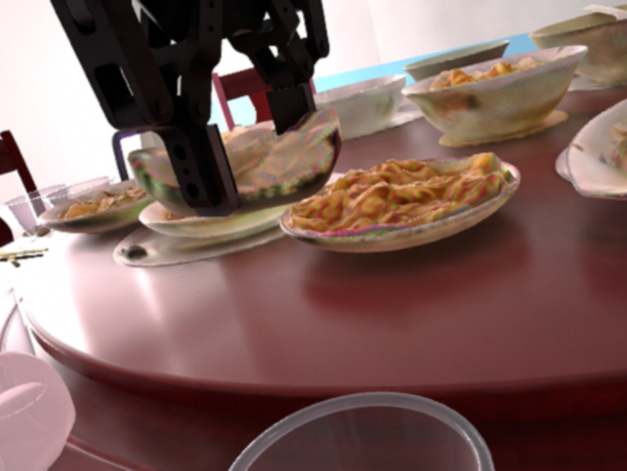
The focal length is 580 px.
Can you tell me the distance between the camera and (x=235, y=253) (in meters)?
0.50

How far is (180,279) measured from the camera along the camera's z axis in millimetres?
468

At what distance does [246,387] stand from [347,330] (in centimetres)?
6.4

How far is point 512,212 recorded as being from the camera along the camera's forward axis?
0.42 metres

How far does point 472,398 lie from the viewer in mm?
239

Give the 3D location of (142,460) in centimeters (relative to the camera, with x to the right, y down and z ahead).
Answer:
(-9.1, 12.1, 30.9)

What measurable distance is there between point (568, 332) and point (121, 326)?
0.941ft

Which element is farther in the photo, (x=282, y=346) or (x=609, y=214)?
(x=609, y=214)

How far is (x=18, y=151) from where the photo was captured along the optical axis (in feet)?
5.49

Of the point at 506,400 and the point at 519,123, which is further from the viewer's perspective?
the point at 519,123

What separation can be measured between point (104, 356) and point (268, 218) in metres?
0.24

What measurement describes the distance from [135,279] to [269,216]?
0.450 feet

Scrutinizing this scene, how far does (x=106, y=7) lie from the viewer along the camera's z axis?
186mm

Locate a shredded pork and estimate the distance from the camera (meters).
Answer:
(406, 205), 0.409 meters

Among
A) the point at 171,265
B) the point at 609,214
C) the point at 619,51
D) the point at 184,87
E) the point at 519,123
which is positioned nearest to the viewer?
the point at 184,87

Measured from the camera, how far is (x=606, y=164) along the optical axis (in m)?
0.40

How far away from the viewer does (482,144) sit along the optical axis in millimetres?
643

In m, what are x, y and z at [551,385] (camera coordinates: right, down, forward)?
(0.094, 0.059, 0.230)
